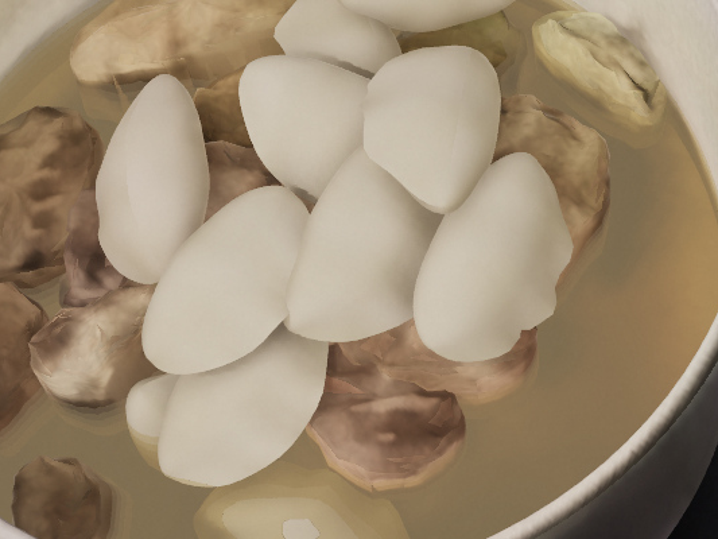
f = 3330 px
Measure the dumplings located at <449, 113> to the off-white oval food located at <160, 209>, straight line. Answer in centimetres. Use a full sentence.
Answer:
The real-world distance between the dumplings located at <449, 113> and the off-white oval food located at <160, 209> is approximately 6.2 cm.
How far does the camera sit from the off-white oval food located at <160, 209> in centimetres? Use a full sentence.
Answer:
In camera coordinates, the off-white oval food located at <160, 209> has a depth of 67.6 cm.
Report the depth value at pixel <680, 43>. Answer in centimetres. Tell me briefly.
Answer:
The depth at pixel <680, 43> is 68.9 cm.
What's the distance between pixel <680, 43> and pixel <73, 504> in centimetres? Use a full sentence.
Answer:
Measured in 3D, the distance from pixel <680, 43> to pixel <73, 504> is 15.7 cm.
